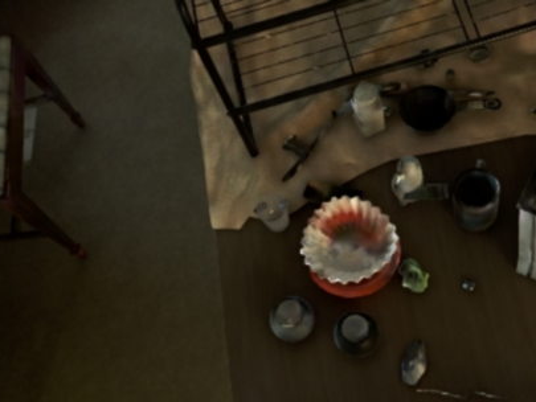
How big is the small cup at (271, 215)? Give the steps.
Real size ≈ 6.0 cm
Opposite edges: (271, 193), (271, 229)
Size in the image = 229 − 193 = 36 px
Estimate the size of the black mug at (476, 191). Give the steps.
Real size ≈ 10.7 cm
Opposite edges: (476, 166), (476, 231)
Size in the image = 231 − 166 = 65 px
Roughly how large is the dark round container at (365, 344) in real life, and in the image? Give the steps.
Real size ≈ 6.8 cm
Opposite edges: (357, 311), (357, 356)
Size in the image = 356 − 311 = 45 px
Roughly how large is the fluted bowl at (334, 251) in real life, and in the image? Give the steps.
Real size ≈ 14.2 cm
Opposite edges: (322, 278), (373, 206)
Size in the image = √((373 − 322)² + (278 − 206)²) = 88 px
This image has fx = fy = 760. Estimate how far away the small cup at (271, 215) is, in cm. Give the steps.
Depth = focal length × real size / size in the image = 760 × 6.0 / 36 = 126.7 cm
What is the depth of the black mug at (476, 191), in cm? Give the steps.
Depth = focal length × real size / size in the image = 760 × 10.7 / 65 = 125.1 cm
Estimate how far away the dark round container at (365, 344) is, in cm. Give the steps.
Depth = focal length × real size / size in the image = 760 × 6.8 / 45 = 114.8 cm
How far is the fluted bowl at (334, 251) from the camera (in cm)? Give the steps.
Depth = focal length × real size / size in the image = 760 × 14.2 / 88 = 122.6 cm
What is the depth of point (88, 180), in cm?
232.0
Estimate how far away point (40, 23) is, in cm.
259.8
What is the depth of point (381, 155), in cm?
130.4
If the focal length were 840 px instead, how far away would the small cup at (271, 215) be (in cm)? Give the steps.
Depth = focal length × real size / size in the image = 840 × 6.0 / 36 = 140.0 cm
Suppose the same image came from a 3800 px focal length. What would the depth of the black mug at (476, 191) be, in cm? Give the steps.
Depth = focal length × real size / size in the image = 3800 × 10.7 / 65 = 625.5 cm
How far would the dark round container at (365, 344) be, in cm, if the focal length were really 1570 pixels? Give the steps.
Depth = focal length × real size / size in the image = 1570 × 6.8 / 45 = 237.2 cm
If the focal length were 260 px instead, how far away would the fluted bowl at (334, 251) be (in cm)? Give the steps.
Depth = focal length × real size / size in the image = 260 × 14.2 / 88 = 42.0 cm
